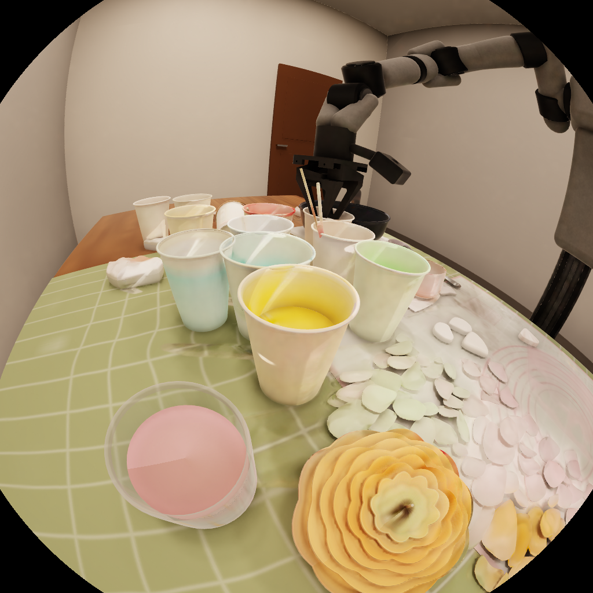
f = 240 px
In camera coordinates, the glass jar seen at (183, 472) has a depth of 9.2 cm.
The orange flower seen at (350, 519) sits 7.0 cm from the camera.
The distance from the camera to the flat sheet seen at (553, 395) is 16.8 cm.
